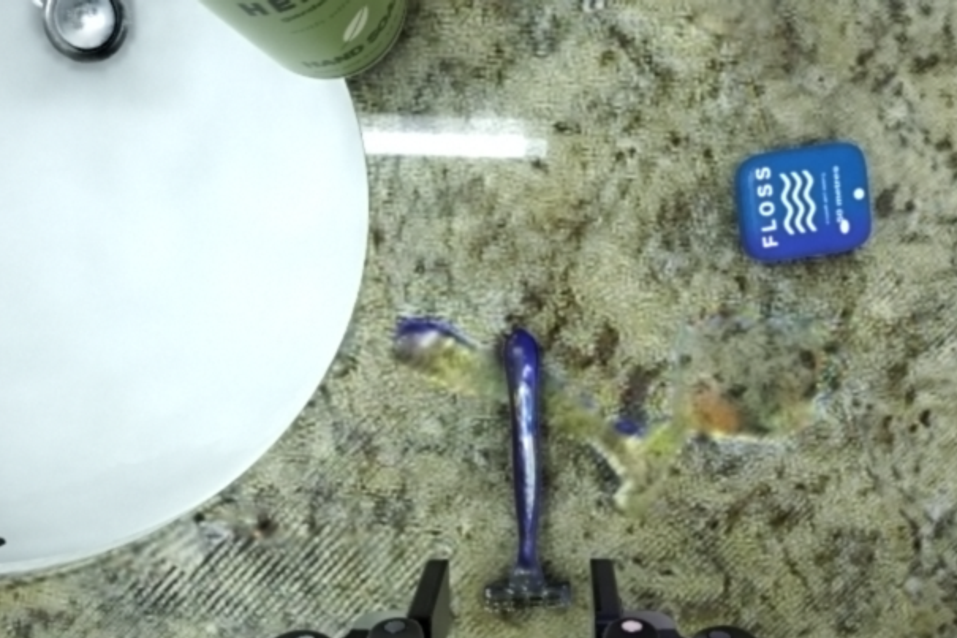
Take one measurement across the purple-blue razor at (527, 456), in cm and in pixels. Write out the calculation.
True size ≈ 12.3 cm
Edge pixels: (527, 332), (527, 610)
Size in pixels = 610 - 332 = 278 px
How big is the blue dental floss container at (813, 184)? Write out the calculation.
True size ≈ 5.3 cm
Edge pixels: (737, 210), (869, 192)
Size in pixels = √((869 - 737)² + (210 - 192)²) = 133 px
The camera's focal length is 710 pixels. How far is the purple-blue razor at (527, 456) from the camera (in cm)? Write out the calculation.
Distance = focal length × true size / size in pixels = 710 × 12.3 / 278 = 31.4 cm
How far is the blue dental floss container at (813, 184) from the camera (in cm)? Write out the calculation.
Distance = focal length × true size / size in pixels = 710 × 5.3 / 133 = 28.3 cm
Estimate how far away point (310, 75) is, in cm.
28.5
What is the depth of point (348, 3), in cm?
23.5
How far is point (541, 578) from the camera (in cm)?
31.0
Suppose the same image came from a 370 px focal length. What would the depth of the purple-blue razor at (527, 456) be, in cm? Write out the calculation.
Distance = focal length × true size / size in pixels = 370 × 12.3 / 278 = 16.4 cm
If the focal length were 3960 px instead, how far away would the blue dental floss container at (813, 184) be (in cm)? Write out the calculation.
Distance = focal length × true size / size in pixels = 3960 × 5.3 / 133 = 157.8 cm
